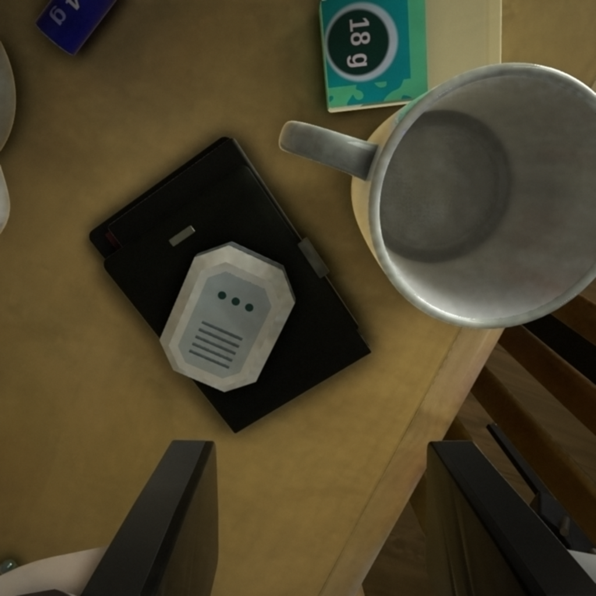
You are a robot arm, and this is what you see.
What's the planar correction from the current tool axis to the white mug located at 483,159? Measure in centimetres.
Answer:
right by 7.7 cm, then up by 8.1 cm
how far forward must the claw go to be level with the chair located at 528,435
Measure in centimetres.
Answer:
24.3 cm
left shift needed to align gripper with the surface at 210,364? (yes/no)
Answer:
yes
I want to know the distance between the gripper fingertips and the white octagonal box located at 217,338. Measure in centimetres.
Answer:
12.8 cm
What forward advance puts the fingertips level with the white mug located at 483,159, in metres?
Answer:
0.140 m
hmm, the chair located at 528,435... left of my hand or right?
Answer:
right
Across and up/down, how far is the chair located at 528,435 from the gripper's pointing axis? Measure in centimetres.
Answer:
right by 15.2 cm, then down by 8.2 cm
